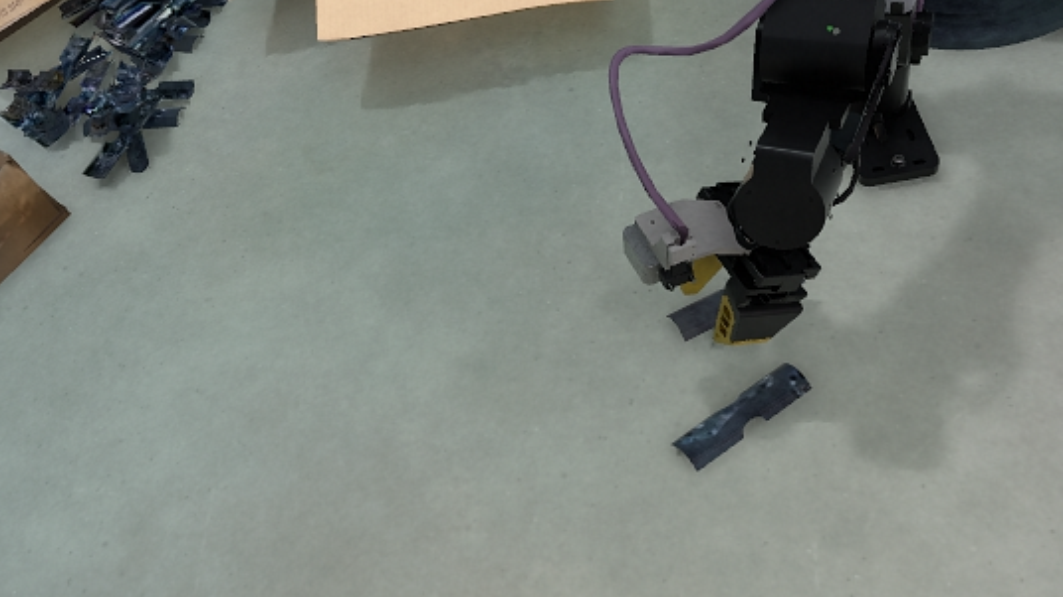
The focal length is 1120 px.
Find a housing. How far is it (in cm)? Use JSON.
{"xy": [740, 413], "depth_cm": 89.0}
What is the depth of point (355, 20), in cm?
118.5
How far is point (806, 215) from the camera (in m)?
0.699
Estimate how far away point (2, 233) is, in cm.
121.4
